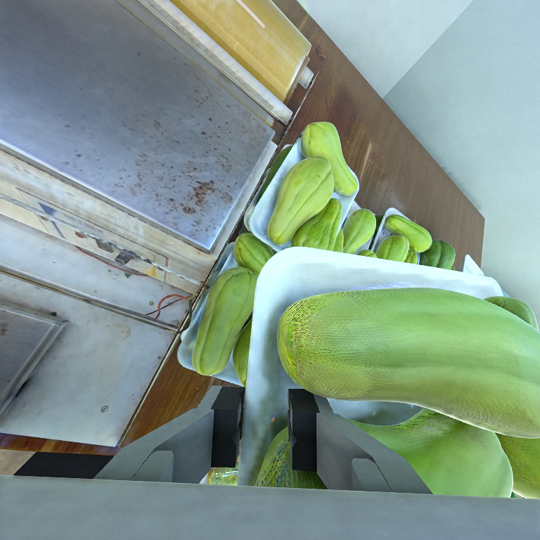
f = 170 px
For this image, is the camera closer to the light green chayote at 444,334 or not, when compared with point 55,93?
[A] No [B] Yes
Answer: B
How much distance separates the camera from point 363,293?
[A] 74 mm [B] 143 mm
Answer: A
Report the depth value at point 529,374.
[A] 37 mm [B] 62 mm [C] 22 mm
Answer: B
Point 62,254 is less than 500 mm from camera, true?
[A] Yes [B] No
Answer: A
